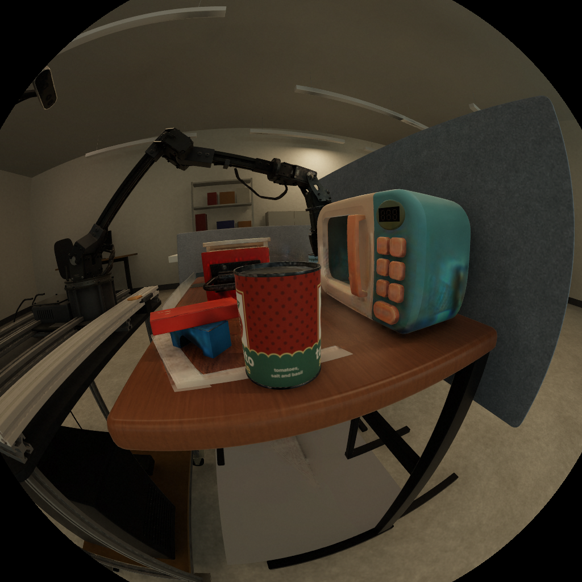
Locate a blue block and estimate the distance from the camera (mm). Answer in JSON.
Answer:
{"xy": [211, 338], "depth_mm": 190}

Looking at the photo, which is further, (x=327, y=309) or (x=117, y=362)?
(x=117, y=362)

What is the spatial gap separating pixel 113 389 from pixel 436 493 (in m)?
1.63

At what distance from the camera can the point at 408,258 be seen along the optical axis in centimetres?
18.6

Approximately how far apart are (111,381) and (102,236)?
1310 millimetres

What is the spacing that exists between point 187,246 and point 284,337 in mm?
639

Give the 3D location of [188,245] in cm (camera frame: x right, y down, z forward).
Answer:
(-32.4, -14.3, 66.6)

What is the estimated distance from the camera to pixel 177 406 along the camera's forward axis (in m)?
0.13

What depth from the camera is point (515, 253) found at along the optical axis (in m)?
0.17

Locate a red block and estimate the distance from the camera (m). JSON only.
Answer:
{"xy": [182, 315], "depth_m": 0.187}

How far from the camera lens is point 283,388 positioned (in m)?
0.15

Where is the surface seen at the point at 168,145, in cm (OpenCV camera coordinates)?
(-19.5, -23.1, 27.8)

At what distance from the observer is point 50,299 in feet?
0.89

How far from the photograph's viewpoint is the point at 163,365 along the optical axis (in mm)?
176

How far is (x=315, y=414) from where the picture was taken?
0.433ft

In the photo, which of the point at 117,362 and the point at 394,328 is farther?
the point at 117,362

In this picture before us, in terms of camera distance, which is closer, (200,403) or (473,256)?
(200,403)

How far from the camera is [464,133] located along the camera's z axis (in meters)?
0.19

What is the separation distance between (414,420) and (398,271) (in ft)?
3.10
